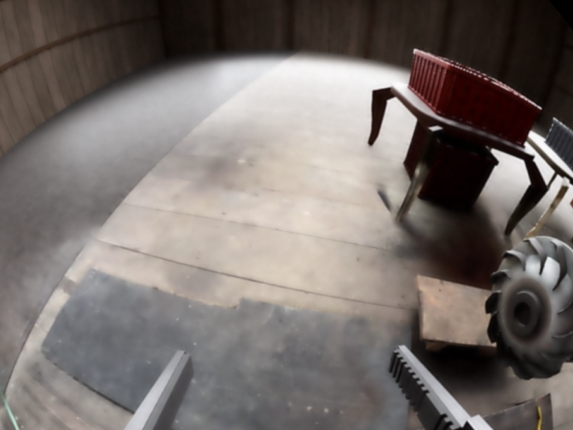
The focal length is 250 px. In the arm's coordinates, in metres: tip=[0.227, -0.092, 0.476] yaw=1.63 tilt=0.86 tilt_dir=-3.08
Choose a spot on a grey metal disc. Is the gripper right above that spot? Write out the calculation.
Grey metal disc: at (531, 281)
Going straight down, the gripper lands at: (280, 409)
Error right in the image ≈ 0.338 m
Error up in the image ≈ 0.070 m
Image right, in the arm's axes = (cos(yaw), sin(yaw)) = (cos(1.63), sin(1.63)) = (-0.059, 0.998)
Image up, in the arm's axes = (-sin(yaw), cos(yaw)) = (-0.998, -0.059)
Move = error right × image right + error up × image up = 0.338 × (-0.059, 0.998) + 0.070 × (-0.998, -0.059) = (-0.090, 0.333) m
Target = tip + move = (0.227, -0.092) + (-0.090, 0.333) = (0.137, 0.241) m
Length of the move = √((-0.090)² + 0.333²) = 0.345 m
Lined up (within 0.02 m)? 0.345 ≥ 0.02, so no
